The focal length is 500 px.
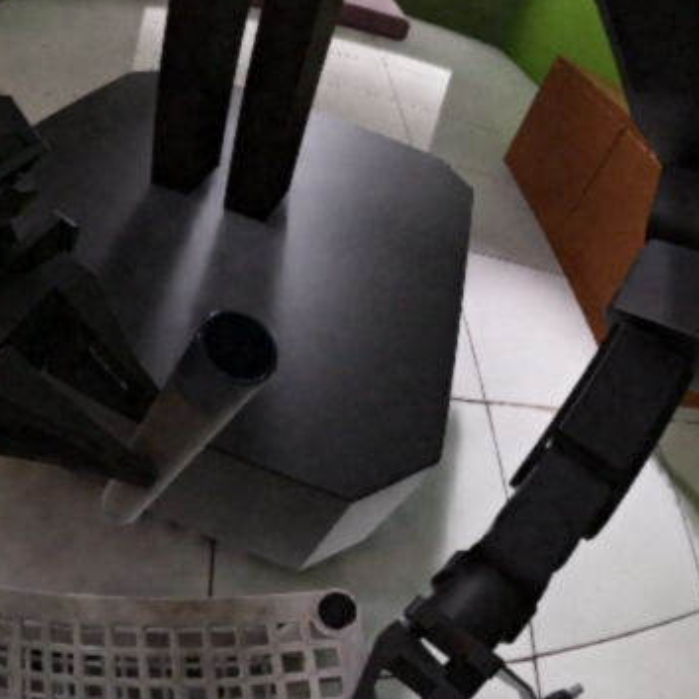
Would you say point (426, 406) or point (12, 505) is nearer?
point (426, 406)

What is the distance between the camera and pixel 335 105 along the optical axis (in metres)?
1.36

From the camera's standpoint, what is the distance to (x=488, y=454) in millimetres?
712

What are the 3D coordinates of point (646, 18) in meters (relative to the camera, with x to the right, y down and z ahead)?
(0.179, -0.199, 0.213)

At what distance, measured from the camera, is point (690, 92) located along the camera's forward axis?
0.759ft

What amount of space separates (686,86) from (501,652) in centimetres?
61.7

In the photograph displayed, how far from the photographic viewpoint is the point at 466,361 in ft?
2.70

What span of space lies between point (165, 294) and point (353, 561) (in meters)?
0.37

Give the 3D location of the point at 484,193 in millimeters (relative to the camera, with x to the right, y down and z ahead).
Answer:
(362, -421, 1255)

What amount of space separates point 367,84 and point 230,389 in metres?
1.73

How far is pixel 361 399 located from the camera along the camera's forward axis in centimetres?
40.5

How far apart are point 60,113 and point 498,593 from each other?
2.452 feet

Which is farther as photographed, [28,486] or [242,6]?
[28,486]

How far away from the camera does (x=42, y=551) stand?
1.469 ft

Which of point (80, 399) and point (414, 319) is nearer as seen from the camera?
point (80, 399)

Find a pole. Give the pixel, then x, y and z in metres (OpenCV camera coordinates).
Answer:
(212,379), at (-0.036, 0.008, 0.127)

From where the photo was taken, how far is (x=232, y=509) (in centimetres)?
41.4

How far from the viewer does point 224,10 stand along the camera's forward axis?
37.3cm
